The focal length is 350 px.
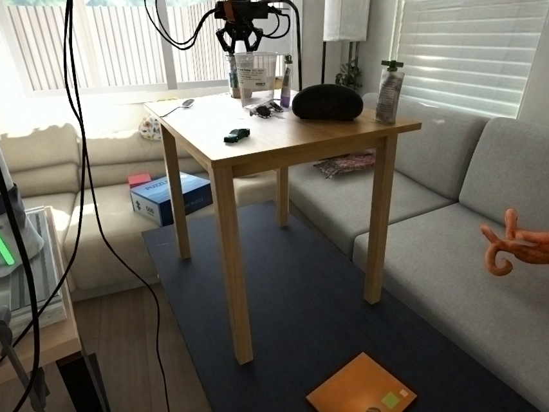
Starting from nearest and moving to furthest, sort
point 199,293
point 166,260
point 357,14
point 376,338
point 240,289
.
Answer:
point 240,289
point 376,338
point 199,293
point 166,260
point 357,14

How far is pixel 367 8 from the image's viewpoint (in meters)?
2.315

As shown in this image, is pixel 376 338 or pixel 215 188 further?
pixel 376 338

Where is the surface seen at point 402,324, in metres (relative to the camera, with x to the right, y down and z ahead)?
(0.352, 0.324, 0.967)

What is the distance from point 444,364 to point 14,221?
918mm

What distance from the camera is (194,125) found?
0.799m

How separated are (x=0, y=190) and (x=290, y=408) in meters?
0.706

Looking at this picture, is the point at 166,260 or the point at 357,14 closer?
the point at 166,260

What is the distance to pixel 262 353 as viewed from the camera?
884mm

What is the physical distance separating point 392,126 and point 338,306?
54.1cm

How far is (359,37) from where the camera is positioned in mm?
2382

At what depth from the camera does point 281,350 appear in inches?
35.14

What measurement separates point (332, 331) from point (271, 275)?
292 millimetres

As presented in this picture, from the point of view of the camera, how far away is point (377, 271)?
992mm

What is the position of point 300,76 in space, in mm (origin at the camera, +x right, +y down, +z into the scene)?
(185, -908, 2473)

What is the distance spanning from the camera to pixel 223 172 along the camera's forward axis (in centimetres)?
64.3

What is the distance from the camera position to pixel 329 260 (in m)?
1.236
